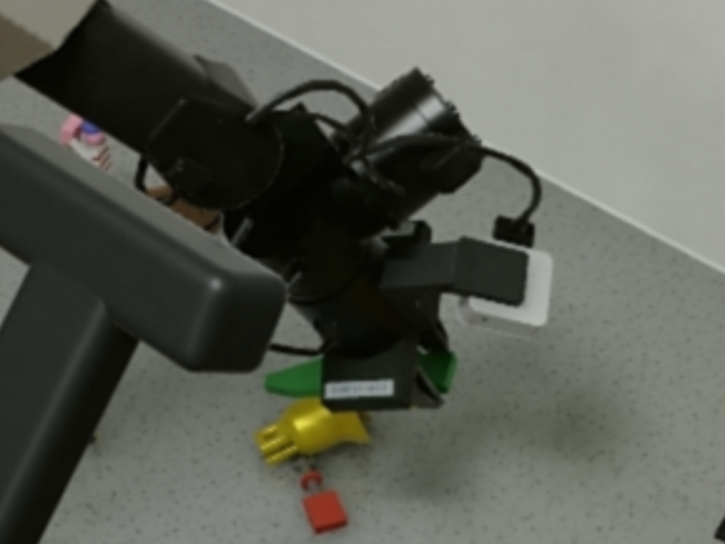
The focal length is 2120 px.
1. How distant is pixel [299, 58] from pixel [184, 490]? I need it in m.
0.47
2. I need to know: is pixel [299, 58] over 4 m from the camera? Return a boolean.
False
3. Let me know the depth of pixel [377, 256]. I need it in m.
1.07
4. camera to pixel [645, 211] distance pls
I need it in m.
1.44
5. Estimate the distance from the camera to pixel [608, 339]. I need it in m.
1.36
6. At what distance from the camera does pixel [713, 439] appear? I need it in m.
1.28
